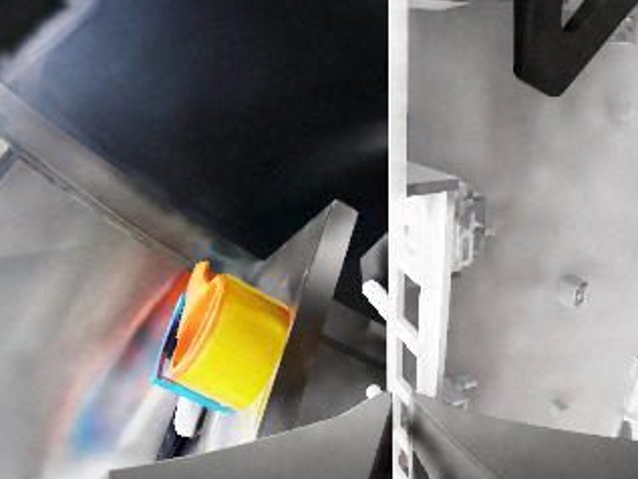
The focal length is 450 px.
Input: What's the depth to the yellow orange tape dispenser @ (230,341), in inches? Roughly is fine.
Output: 11
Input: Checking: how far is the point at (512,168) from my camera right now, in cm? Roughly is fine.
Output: 12
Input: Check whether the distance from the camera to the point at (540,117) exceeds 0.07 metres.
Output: Yes.
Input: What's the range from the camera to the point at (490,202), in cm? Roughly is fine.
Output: 12
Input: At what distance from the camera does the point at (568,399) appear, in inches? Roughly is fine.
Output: 6
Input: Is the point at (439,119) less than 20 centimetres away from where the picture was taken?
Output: Yes.
